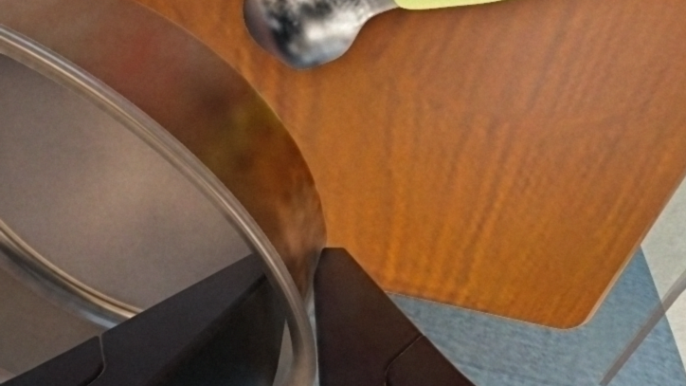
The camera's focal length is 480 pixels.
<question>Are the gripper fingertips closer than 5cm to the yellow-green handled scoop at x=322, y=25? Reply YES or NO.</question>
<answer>NO</answer>
